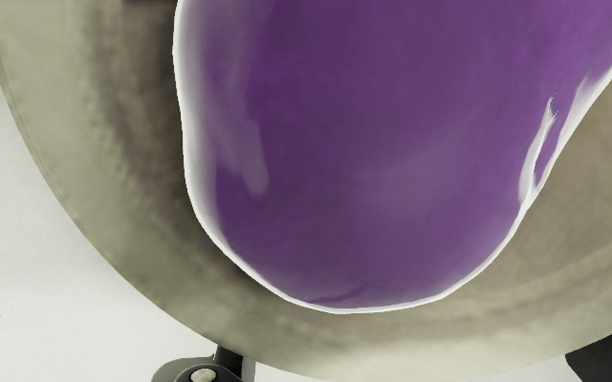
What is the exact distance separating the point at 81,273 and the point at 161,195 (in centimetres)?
5.9

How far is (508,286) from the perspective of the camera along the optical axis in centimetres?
12.9

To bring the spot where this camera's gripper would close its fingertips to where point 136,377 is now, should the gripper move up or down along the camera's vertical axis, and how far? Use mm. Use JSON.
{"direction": "down", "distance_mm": 21}

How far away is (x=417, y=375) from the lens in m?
0.127

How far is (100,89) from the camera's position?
0.087m

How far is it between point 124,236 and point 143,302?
5.9 cm

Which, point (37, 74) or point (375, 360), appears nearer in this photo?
point (37, 74)

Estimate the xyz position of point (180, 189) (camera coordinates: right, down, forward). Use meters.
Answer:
(-0.023, 0.000, 0.103)

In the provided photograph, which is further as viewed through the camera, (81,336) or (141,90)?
(81,336)

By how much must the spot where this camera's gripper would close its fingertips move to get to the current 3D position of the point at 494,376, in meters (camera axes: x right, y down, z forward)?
(0.033, 0.027, 0.018)

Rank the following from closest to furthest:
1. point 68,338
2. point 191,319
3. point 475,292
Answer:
1. point 191,319
2. point 475,292
3. point 68,338

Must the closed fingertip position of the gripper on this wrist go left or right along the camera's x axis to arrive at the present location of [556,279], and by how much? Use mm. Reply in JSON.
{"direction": "right", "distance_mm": 28}

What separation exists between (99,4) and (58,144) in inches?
0.88

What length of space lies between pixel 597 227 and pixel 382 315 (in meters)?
0.052

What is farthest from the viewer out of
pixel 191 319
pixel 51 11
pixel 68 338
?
pixel 68 338

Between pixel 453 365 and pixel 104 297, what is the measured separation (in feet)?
0.294

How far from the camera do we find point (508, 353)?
0.128 meters

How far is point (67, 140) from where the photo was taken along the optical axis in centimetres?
8.8

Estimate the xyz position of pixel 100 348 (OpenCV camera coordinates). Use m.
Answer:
(-0.057, 0.044, 0.158)

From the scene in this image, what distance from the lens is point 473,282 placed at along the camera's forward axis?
0.130m

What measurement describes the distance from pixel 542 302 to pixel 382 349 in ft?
0.125

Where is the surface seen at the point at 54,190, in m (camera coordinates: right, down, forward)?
(-0.041, 0.000, 0.092)

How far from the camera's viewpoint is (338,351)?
0.120 metres

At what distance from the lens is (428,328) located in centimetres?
12.6

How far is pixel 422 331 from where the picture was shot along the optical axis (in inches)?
4.94

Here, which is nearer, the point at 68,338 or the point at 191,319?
the point at 191,319

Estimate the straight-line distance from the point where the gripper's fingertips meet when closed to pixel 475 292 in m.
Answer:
0.041
